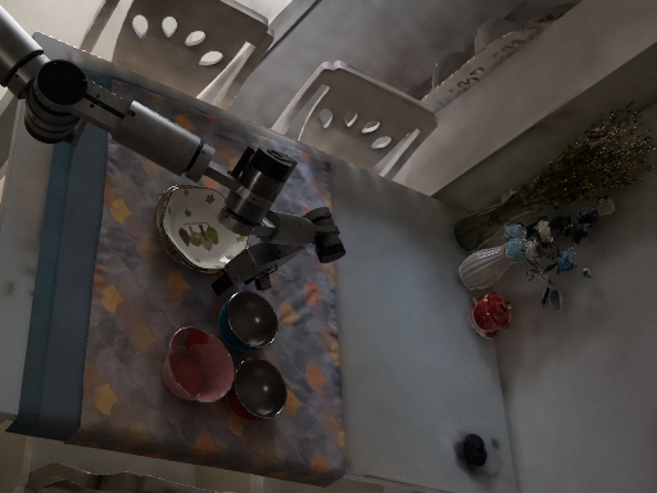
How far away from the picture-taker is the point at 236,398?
1683 mm

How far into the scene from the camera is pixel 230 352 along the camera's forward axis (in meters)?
1.792

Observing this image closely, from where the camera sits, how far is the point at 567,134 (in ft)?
7.335

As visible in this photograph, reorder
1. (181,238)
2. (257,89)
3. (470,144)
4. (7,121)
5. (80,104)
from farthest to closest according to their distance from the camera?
1. (257,89)
2. (470,144)
3. (7,121)
4. (181,238)
5. (80,104)

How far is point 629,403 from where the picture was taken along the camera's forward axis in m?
1.968

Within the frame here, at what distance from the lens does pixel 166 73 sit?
2.110m

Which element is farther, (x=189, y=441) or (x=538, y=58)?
(x=538, y=58)

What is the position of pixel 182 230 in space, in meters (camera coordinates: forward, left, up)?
(1.831, 0.301, 0.033)

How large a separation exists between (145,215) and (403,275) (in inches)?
28.33

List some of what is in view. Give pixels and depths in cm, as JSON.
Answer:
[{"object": "blue steel bowl", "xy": [248, 329], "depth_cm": 183.9}, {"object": "green glass vase", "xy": [501, 215], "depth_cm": 234.2}, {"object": "white chair", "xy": [368, 96], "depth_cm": 225.1}, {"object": "magenta steel bowl", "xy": [247, 397], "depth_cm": 176.4}, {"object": "white ribbed vase", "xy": [472, 277], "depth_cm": 232.1}]

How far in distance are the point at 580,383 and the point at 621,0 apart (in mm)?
905

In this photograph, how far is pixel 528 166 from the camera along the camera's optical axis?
2350 mm

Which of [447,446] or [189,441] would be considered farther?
[447,446]

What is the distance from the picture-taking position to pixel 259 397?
177.8cm

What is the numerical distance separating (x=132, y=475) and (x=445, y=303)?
111.4 cm

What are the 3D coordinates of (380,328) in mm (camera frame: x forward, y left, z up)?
(2105, -124, -194)

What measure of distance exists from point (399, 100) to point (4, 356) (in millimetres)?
1200

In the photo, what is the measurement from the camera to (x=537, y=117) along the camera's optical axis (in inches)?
86.61
